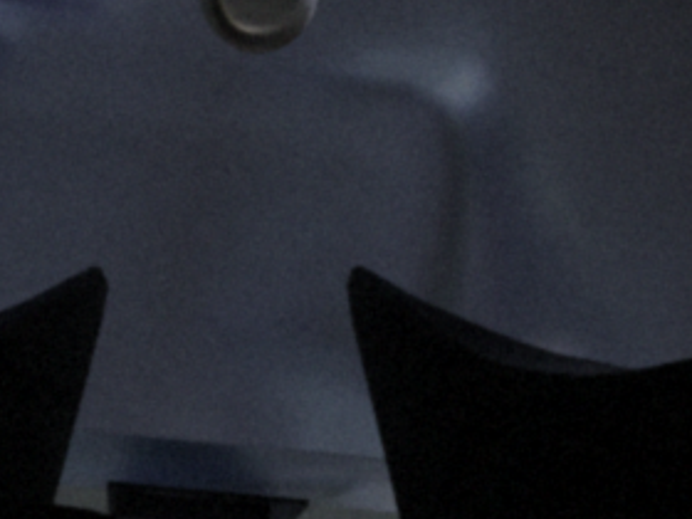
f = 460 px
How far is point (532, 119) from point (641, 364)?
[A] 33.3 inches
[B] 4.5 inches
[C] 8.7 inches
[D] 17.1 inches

B

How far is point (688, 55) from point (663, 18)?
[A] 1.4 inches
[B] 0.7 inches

B

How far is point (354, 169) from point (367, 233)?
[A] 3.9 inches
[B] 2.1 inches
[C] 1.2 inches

B

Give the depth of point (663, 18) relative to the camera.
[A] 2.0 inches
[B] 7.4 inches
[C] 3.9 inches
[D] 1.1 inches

B

